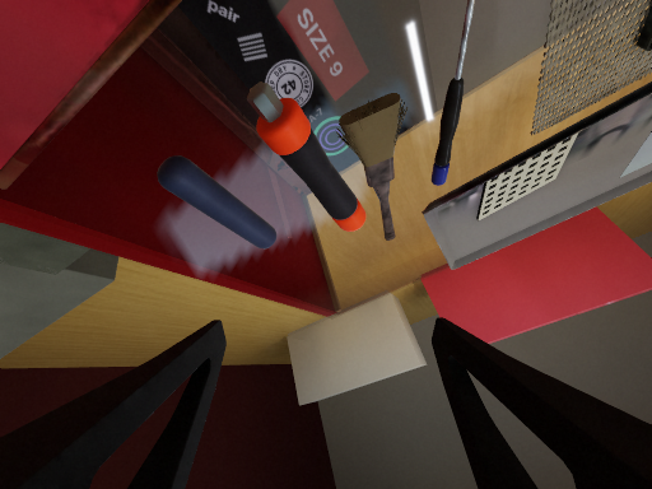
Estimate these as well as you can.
The laptop bottom cover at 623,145 sits 40.8 centimetres from the gripper's fingertips.
The three-part move needed to put the fingertips on the blue cylinder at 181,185 is 9.0 centimetres left, 4.4 centimetres up and 7.6 centimetres forward.
Lining up the fingers on the flat brush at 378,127 means moving them 3.5 centimetres right and 7.5 centimetres up.
The forward offset of the woven mat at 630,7 from the gripper's fingertips along the gripper's pointing direction is 12.9 centimetres.
Measured sideways from the fingers, the position of the woven mat is 19.1 centimetres right.
Along where the gripper points, the separation between its tips and the flat brush is 11.0 centimetres.
Laterally, the long screwdriver at 447,131 lies away from the gripper tips by 9.1 centimetres right.
